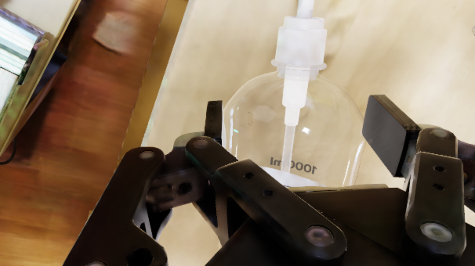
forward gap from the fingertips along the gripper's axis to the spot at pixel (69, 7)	18.1 cm
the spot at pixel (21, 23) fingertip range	25.9 cm
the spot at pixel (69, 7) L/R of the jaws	Left
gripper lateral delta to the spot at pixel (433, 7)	13.2 cm to the right
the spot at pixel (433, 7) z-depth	26.3 cm
